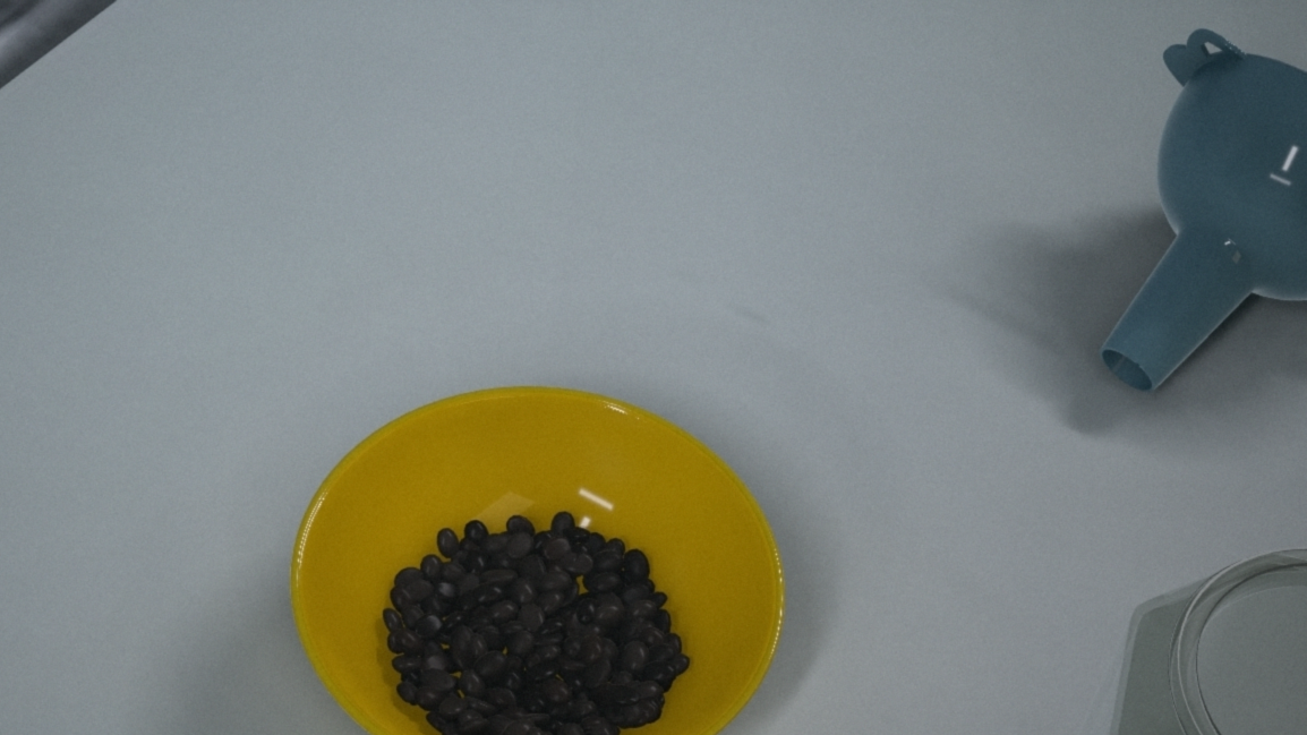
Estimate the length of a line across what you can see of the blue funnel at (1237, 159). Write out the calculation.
Actual span ~ 10.4 cm
Endpoints: (1198, 345), (1260, 55)
Apparent span = sqrt((1260 - 1198)**2 + (345 - 55)**2) = 297 px
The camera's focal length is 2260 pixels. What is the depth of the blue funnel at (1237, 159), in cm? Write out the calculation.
Depth = focal length * actual span / apparent span = 2260 * 10.4 / 297 = 79.1 cm
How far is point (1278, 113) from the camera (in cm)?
78.7
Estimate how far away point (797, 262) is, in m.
0.852
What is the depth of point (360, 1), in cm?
92.7
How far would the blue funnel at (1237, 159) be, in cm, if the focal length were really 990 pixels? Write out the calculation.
Depth = focal length * actual span / apparent span = 990 * 10.4 / 297 = 34.7 cm
